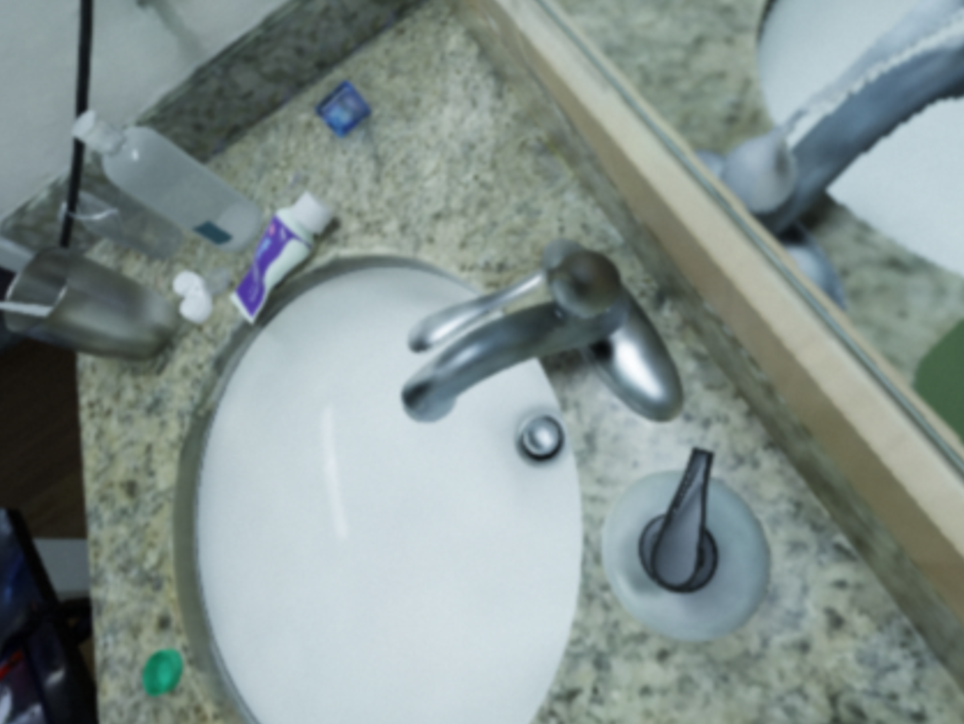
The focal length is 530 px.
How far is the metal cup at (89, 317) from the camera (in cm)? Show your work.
Real size ≈ 8.1 cm
Endpoints: (78, 352), (106, 267)
Size in the image = √((106 − 78)² + (352 − 267)²) = 89 px
Depth = focal length × real size ÷ size in the image = 530 × 8.1 ÷ 89 = 48.2 cm
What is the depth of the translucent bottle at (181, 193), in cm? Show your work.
Real size ≈ 5.8 cm
Endpoints: (166, 216), (201, 163)
Size in the image = √((201 − 166)² + (216 − 163)²) = 64 px
Depth = focal length × real size ÷ size in the image = 530 × 5.8 ÷ 64 = 48.0 cm
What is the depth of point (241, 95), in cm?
57.5
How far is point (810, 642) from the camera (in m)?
0.284
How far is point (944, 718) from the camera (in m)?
0.257
